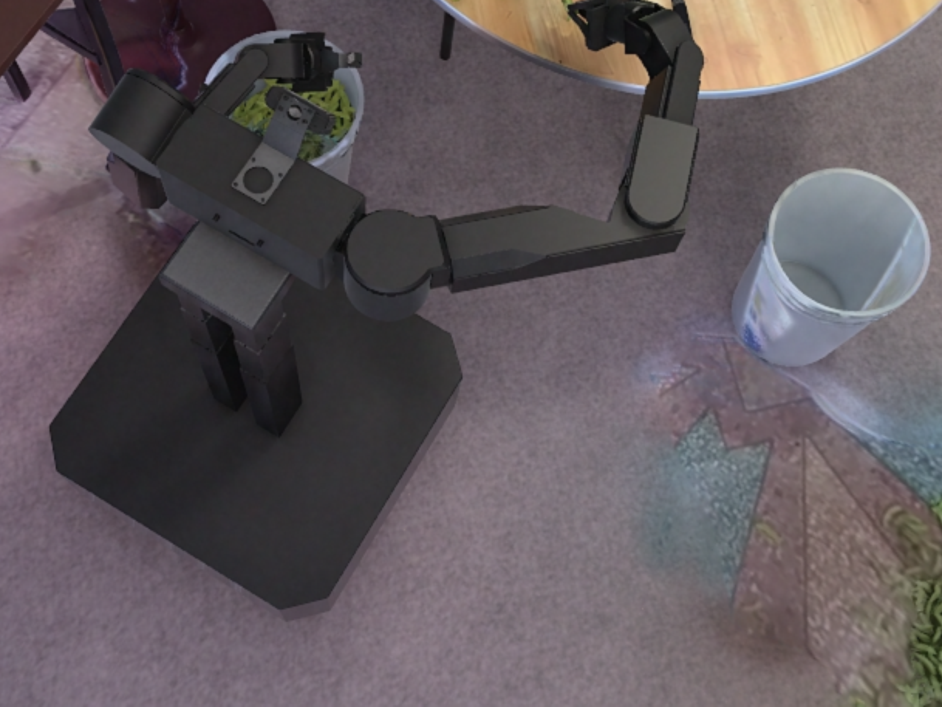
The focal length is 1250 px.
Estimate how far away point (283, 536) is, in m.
2.26
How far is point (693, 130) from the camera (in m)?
1.72
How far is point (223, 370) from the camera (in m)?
2.09
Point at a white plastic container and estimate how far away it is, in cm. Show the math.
Location: (859, 243)
Opposite edges: (733, 319), (911, 201)
Span in pixels = √((911 - 733)² + (319 - 201)²) = 214 px
Real span ≈ 43.7 cm
Depth = focal length · real span / span in pixels = 1250 · 43.7 / 214 = 255.3 cm
